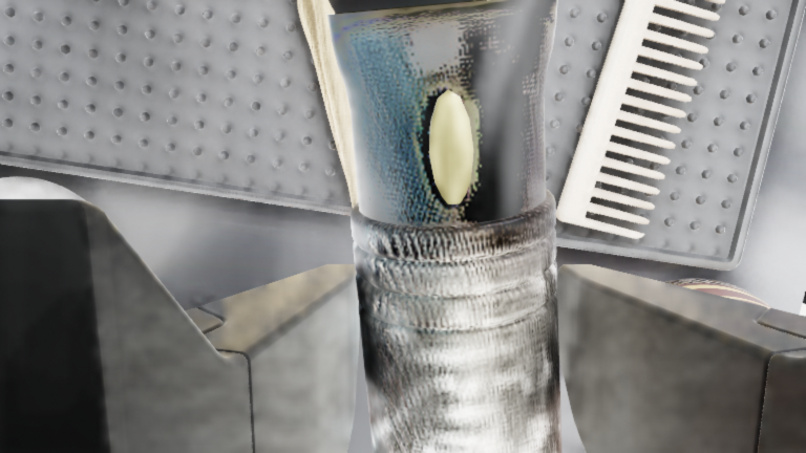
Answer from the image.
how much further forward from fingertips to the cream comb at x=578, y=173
around 134 millimeters

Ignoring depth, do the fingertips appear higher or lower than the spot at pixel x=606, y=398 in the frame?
higher

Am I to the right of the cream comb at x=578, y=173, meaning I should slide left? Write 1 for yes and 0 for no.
0

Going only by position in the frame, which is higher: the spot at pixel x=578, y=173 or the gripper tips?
the spot at pixel x=578, y=173

